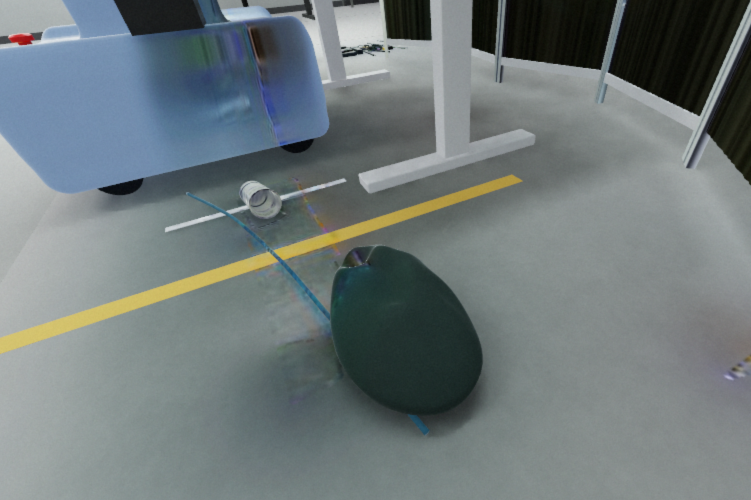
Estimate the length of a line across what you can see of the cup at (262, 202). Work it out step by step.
True span ≈ 10.3 cm
Edge pixels: (239, 190), (278, 211)
Span in the image = √((278 − 239)² + (211 − 190)²) = 44 px
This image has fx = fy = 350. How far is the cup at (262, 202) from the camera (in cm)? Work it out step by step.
Distance = focal length × true span ÷ span in the image = 350 × 10.3 ÷ 44 = 81.9 cm
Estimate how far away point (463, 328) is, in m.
0.443
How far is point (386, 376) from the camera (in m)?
0.411
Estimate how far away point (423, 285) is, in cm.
46.1
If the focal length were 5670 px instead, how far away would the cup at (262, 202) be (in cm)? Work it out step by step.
Distance = focal length × true span ÷ span in the image = 5670 × 10.3 ÷ 44 = 1327.3 cm
